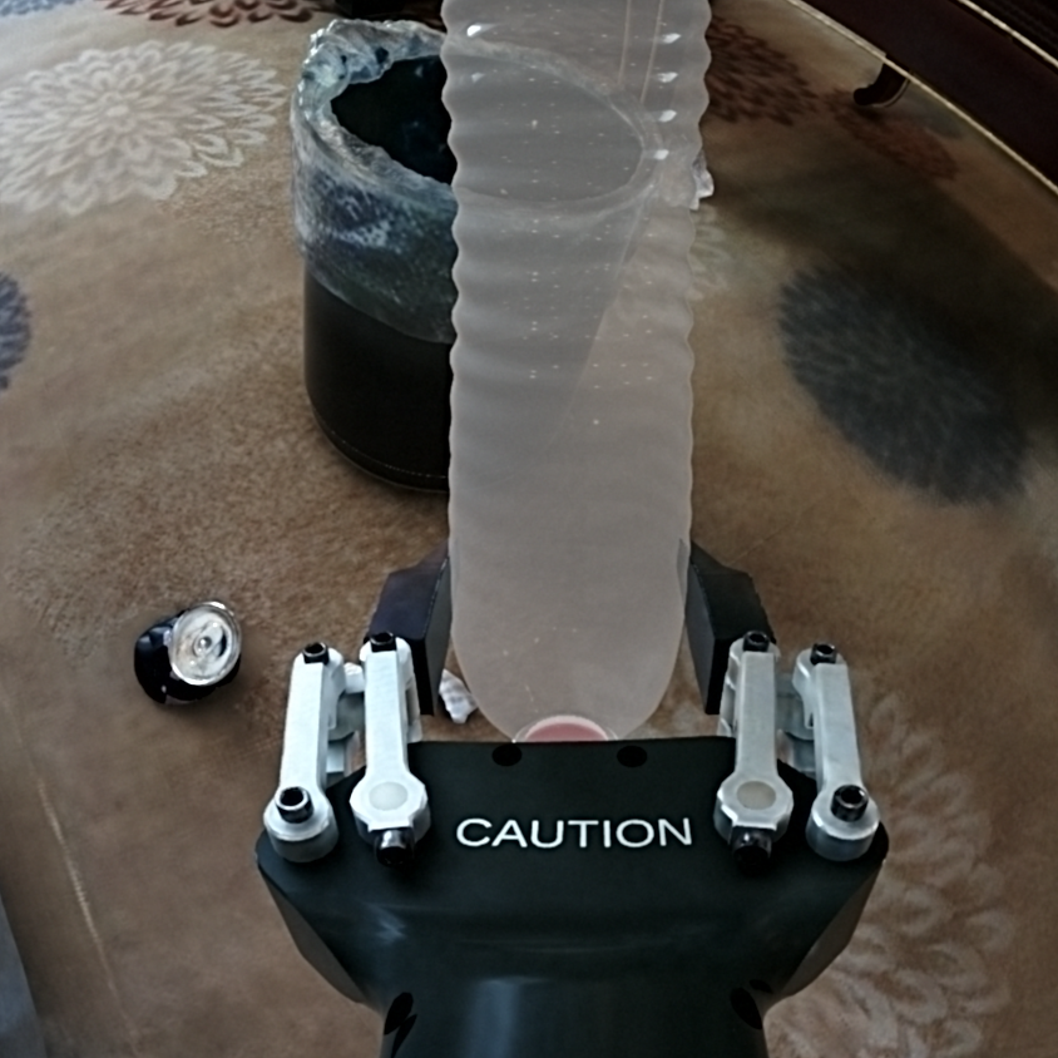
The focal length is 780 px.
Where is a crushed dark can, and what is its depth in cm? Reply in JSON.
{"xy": [173, 670], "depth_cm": 44.2}
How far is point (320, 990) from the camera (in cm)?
37.3
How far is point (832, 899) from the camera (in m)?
0.089
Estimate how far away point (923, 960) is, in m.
0.454
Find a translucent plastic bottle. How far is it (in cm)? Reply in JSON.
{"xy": [539, 100], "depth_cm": 12.8}
